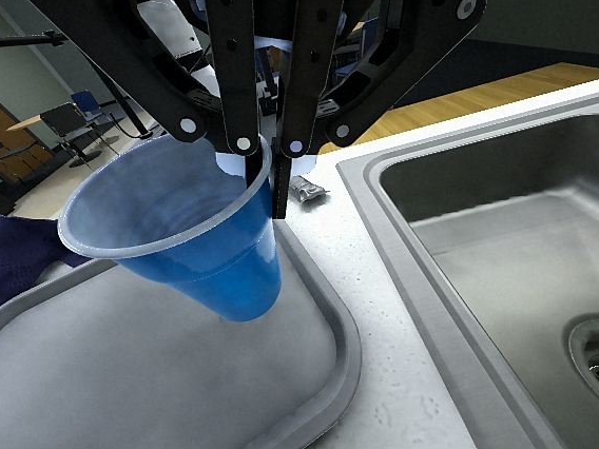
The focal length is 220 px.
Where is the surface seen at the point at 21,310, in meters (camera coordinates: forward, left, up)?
(0.288, 0.378, -0.115)

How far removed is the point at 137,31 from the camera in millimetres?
66

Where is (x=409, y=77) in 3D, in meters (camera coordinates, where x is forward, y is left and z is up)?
(0.074, -0.037, 0.051)

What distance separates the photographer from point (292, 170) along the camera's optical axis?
99 millimetres

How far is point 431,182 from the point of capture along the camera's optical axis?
385 millimetres

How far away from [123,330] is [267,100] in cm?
57.8

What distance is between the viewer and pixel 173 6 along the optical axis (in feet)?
1.35

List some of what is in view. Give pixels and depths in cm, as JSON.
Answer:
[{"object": "blue plastic cup", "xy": [168, 222], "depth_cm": 14.1}]

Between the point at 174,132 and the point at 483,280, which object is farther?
the point at 483,280

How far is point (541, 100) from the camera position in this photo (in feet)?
1.23

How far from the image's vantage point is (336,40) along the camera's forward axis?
0.218 feet

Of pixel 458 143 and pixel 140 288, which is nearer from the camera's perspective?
pixel 140 288

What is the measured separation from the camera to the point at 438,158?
0.35 metres

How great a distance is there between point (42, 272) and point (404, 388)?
0.53 m

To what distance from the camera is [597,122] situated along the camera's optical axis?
0.33 m

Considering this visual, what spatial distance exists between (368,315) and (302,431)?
97 millimetres

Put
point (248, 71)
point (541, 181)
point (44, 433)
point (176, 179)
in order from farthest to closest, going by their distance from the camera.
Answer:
point (541, 181) > point (44, 433) > point (176, 179) > point (248, 71)

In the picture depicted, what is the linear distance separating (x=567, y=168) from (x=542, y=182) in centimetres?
3.7
